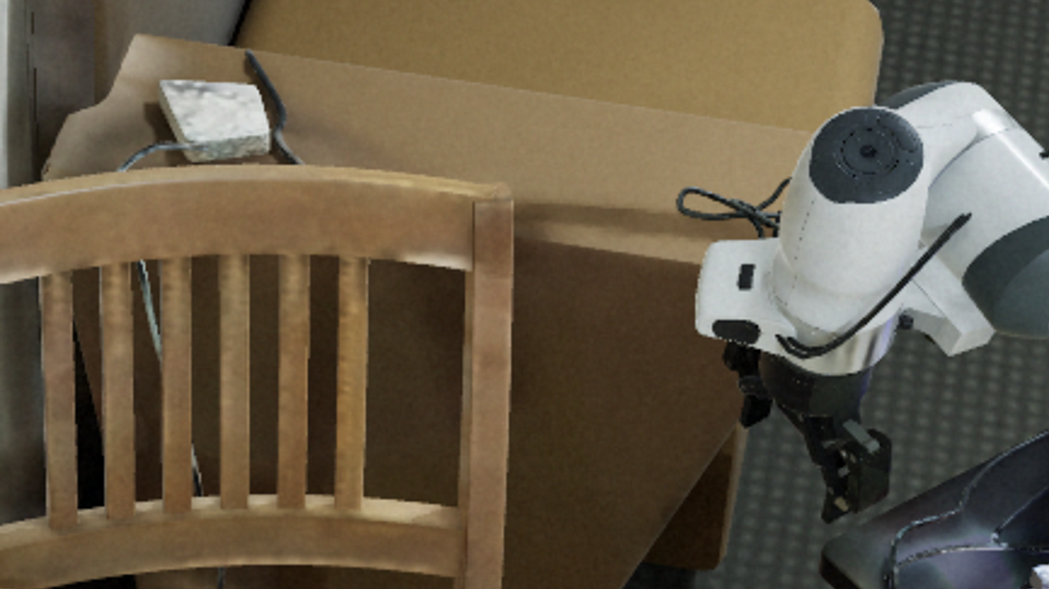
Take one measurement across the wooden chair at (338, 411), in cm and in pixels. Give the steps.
Actual size ≈ 36.0 cm
Edge pixels: (43, 401), (508, 418)
Size in the image = sqrt((508 - 43)^2 + (418 - 401)^2) = 465 px
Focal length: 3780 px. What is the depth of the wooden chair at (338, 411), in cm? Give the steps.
Distance = focal length * actual size / size in the image = 3780 * 36.0 / 465 = 292.6 cm
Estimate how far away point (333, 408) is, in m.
3.591
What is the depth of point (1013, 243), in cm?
232.9
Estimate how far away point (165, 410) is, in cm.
297.2
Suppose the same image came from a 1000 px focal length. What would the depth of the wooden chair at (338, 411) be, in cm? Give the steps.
Distance = focal length * actual size / size in the image = 1000 * 36.0 / 465 = 77.4 cm
